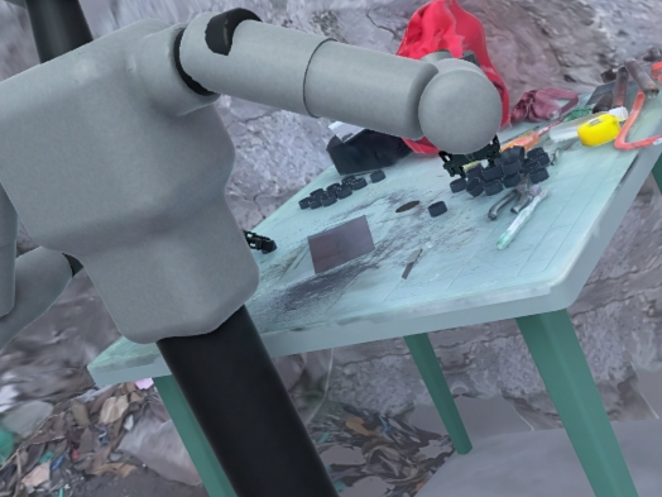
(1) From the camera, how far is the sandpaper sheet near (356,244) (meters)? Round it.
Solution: 1.8 m
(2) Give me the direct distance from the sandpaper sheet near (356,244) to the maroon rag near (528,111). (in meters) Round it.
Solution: 0.5 m
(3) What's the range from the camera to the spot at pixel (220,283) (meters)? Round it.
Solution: 1.4 m
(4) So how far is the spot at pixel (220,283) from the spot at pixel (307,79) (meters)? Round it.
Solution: 0.3 m
